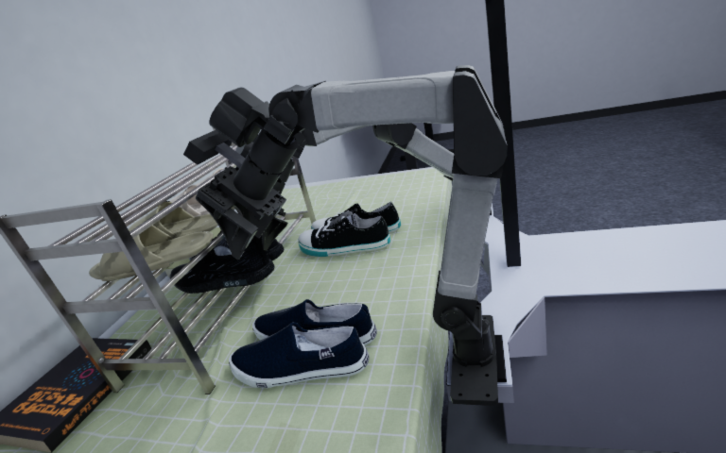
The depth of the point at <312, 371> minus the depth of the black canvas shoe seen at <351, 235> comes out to -15.8 inches.
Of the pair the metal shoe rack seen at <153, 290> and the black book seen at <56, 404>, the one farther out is the black book.
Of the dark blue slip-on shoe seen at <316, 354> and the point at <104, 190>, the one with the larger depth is the point at <104, 190>.
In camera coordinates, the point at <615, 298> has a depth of 33.1 inches.
